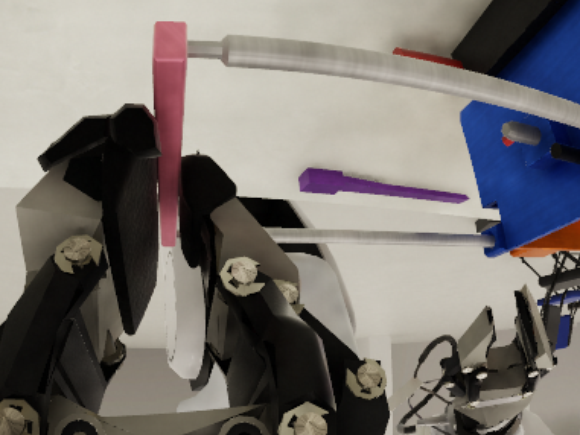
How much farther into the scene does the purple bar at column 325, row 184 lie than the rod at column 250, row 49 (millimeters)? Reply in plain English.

Roughly 295 mm farther from the camera.

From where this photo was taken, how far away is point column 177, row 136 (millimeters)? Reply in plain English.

Estimated at 90 mm.

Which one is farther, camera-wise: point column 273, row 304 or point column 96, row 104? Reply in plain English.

Point column 96, row 104 is more distant.

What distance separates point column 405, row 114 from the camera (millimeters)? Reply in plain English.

About 297 mm from the camera.

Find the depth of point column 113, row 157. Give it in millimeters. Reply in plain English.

Point column 113, row 157 sits about 77 mm away.

